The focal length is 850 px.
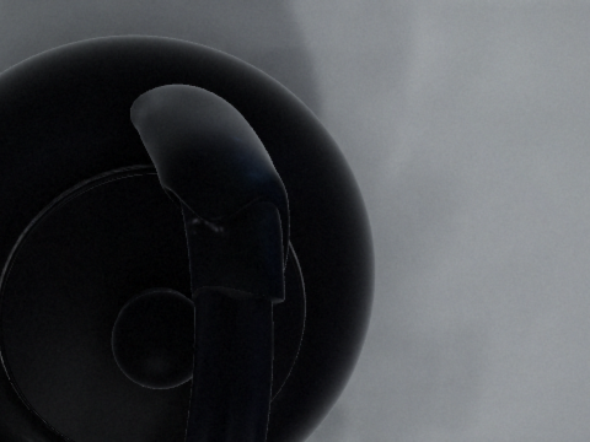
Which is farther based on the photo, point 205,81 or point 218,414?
point 205,81

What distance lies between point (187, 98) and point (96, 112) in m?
0.033

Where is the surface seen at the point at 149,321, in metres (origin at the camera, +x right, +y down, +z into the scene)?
(-0.031, 0.021, 0.179)

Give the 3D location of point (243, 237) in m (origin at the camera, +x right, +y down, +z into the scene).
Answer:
(-0.008, 0.003, 0.140)

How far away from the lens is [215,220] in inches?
5.51

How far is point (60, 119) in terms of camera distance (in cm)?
19.5

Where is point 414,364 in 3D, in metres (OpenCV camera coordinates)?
(0.045, 0.053, 0.320)

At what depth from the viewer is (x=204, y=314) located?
0.444 ft

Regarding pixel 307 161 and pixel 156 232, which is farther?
pixel 307 161

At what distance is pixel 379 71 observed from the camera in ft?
0.962

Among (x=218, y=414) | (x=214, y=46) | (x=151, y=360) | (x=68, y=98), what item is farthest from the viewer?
(x=214, y=46)

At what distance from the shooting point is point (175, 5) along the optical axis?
272 mm

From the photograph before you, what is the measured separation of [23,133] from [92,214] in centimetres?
2.6

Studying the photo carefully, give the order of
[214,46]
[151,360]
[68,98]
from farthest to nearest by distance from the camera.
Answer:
[214,46]
[68,98]
[151,360]

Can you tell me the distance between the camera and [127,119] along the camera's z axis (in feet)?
0.644

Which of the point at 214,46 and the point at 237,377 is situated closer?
the point at 237,377

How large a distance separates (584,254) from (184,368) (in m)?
0.199

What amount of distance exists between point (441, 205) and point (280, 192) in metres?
0.172

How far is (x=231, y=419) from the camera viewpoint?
13.6 centimetres

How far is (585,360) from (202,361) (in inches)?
9.56

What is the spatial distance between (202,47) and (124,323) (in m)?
0.082

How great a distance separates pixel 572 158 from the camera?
0.318 metres

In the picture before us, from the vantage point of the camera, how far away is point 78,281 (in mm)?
191
